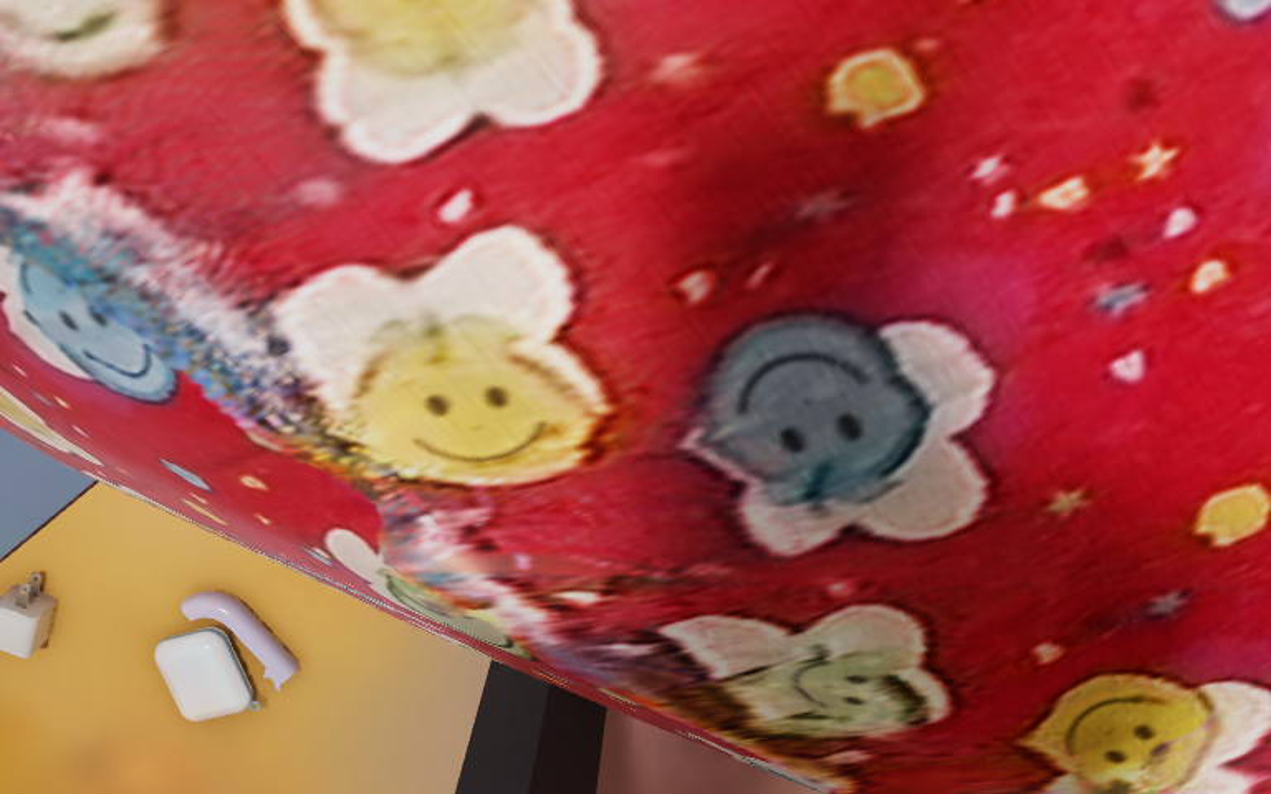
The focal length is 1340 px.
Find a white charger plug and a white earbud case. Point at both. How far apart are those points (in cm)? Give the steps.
White charger plug: at (28, 621), depth ≈ 75.5 cm
White earbud case: at (214, 665), depth ≈ 76.0 cm
Gap across the image ≈ 10.6 cm
Depth gap = 76.0 − 75.5 = 0.5 cm
Distance = √(gap across the image² + depth gap²) = √(10.6² + 0.5²) = 10.6 cm
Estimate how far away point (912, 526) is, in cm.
17.9
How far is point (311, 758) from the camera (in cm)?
80.2
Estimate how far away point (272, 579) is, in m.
0.760
